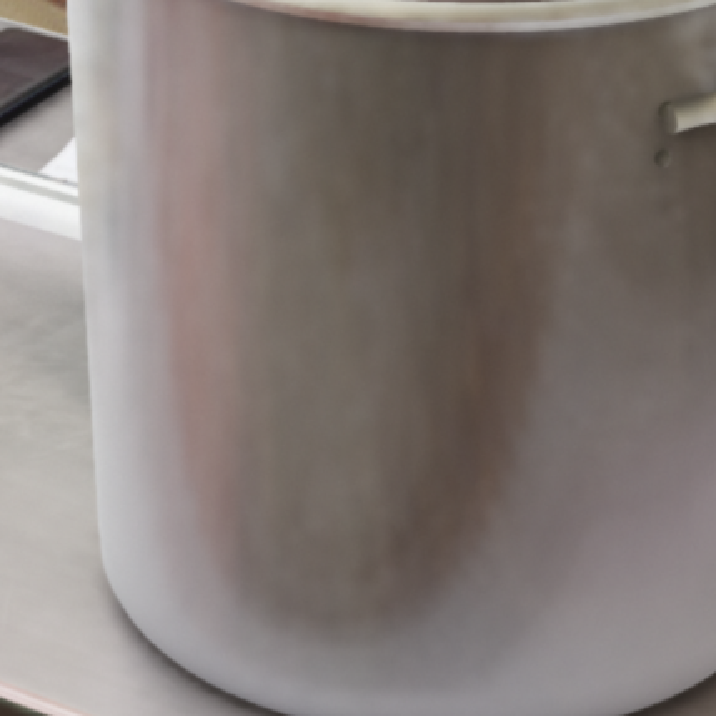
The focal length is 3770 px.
> What's the camera's distance to the point at x=124, y=615?
5.8 feet
> distance from camera to the point at x=207, y=57?
5.1 feet
> Camera-to-point at x=590, y=358 range?
5.2 feet
> Judge whether the point at x=680, y=19 lies more than 8 feet away from the camera.
nope
> What depth would a depth sensor at the camera report for the point at x=140, y=402?
5.5 feet
